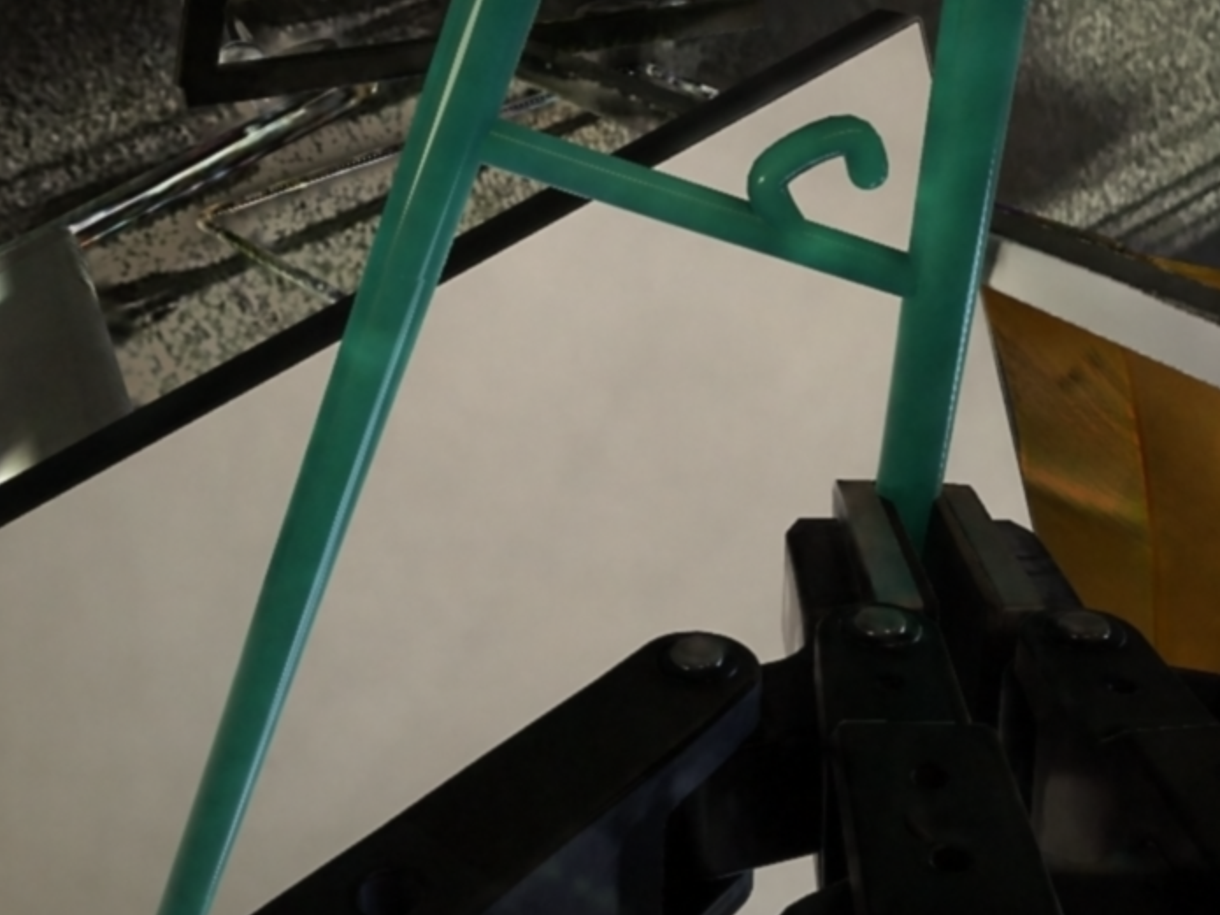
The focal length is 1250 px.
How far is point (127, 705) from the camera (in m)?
0.401
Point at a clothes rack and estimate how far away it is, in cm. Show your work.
Pixel: (1166, 302)
Edges: (1152, 359), (1188, 277)
Size in the image = √((1188 - 1152)² + (359 - 277)²) = 90 px
Physical size ≈ 3.3 cm
Depth = focal length × physical size / size in the image = 1250 × 3.3 / 90 = 45.8 cm
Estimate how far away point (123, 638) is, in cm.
39.2
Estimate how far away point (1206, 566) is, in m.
0.835
